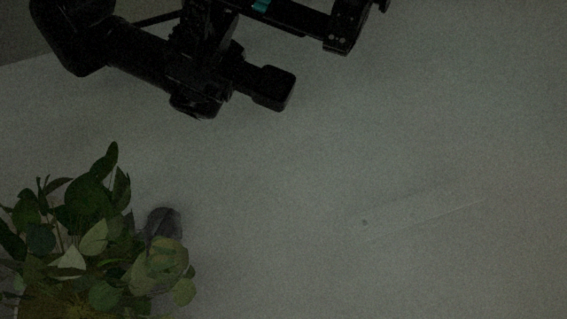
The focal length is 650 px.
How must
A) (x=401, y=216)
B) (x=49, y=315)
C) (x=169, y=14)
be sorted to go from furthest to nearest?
(x=169, y=14) > (x=401, y=216) > (x=49, y=315)

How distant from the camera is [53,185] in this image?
111.8 cm

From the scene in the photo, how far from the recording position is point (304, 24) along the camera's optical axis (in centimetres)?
69.3

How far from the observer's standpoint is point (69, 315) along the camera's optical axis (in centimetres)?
110.1

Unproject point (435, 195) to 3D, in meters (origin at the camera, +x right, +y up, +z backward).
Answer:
(0.310, -0.073, -1.335)

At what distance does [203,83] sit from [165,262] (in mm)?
311

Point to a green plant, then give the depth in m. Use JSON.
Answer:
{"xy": [84, 281], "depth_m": 1.007}

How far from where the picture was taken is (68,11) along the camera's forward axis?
1003 mm

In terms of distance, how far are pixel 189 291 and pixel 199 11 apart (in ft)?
1.68

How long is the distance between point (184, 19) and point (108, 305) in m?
0.51

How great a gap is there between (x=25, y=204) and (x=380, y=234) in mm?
662

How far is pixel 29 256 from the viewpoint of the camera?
3.110 ft

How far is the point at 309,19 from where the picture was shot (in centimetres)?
69.6

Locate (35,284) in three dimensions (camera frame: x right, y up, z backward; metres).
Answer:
(-0.423, -0.214, -1.116)

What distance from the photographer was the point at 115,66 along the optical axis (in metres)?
1.05

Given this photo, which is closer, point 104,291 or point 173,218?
point 104,291

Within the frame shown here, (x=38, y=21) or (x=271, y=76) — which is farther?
(x=38, y=21)

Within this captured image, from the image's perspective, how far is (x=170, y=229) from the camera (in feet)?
3.99
